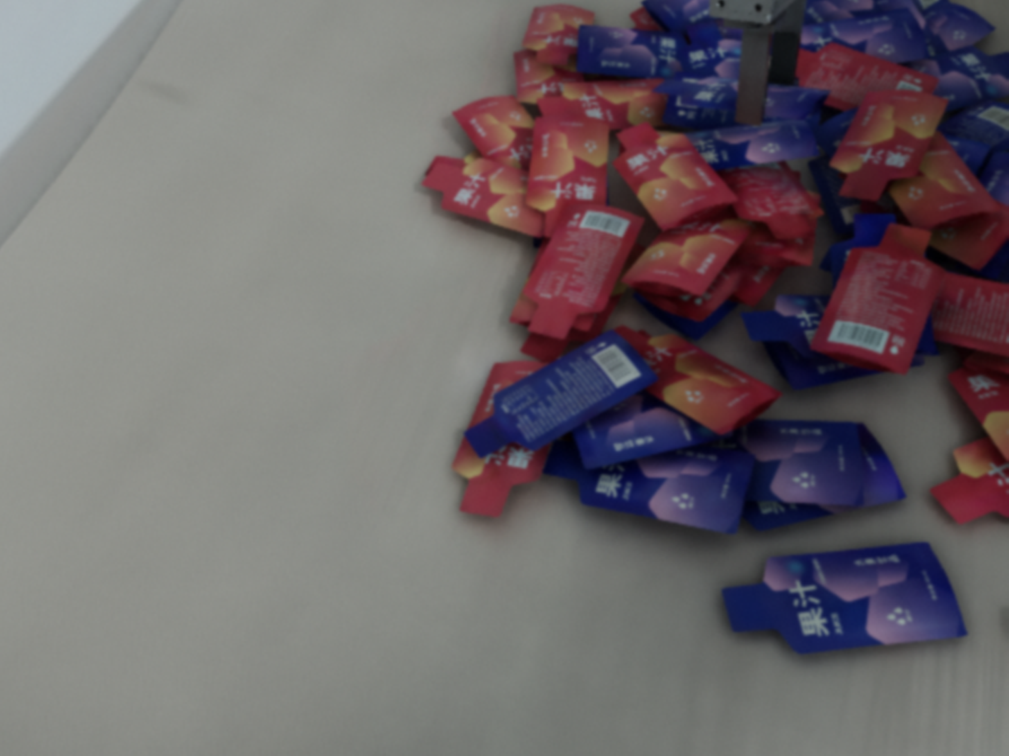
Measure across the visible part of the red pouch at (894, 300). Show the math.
Actual size ≈ 6.5 cm
Opposite edges: (838, 279), (929, 313)
Apparent size = √((929 − 838)² + (313 − 279)²) = 97 px
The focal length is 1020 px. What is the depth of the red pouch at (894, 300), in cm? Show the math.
Distance from the camera = focal length × actual size / apparent size = 1020 × 6.5 / 97 = 68.4 cm
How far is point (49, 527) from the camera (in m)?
0.734
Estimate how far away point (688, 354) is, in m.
0.736
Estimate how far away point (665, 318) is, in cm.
79.5
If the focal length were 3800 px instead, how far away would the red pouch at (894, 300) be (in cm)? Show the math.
Distance from the camera = focal length × actual size / apparent size = 3800 × 6.5 / 97 = 254.6 cm
